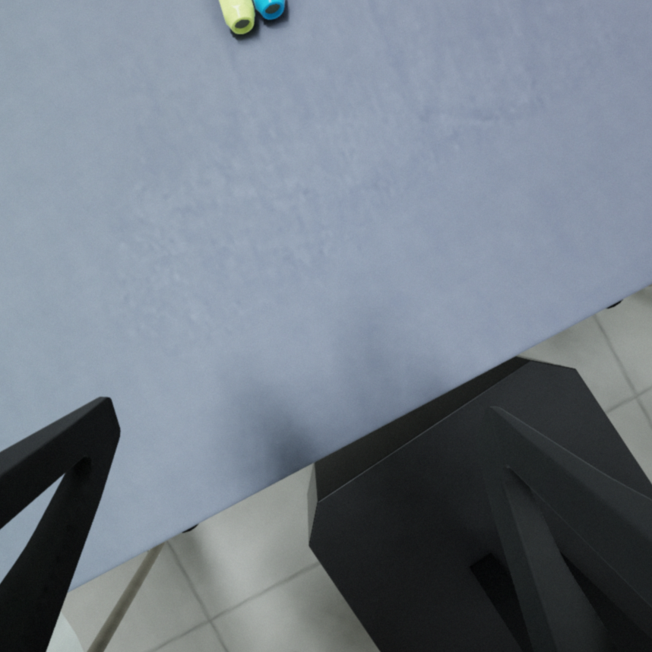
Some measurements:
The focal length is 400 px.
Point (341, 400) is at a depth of 255 millimeters.
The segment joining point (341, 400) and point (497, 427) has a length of 156 millimeters.
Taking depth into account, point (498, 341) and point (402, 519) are 635 millimeters apart.
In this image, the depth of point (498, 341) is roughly 259 millimeters.
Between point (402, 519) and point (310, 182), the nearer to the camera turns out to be point (310, 182).
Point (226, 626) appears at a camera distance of 1022 millimeters.
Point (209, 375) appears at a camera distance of 248 millimeters.
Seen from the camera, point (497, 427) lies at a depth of 103 millimeters.
